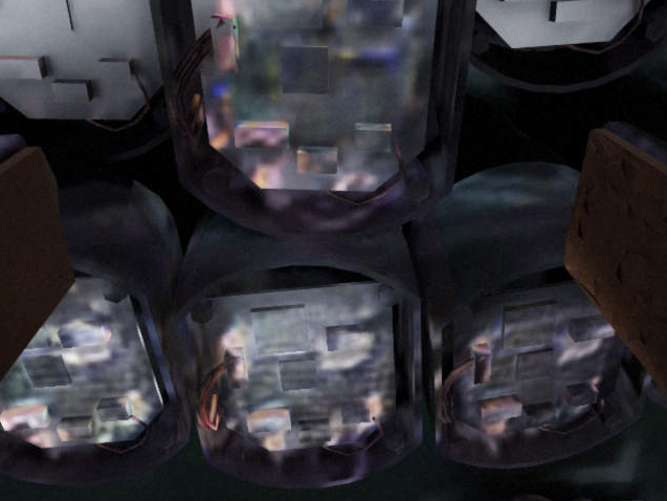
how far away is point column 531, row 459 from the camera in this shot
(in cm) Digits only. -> 17
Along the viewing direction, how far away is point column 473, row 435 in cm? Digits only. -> 18
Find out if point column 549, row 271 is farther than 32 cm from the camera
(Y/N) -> N.
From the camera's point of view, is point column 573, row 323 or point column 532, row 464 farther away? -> point column 532, row 464
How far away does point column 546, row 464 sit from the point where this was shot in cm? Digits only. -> 37
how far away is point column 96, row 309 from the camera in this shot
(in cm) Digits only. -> 14
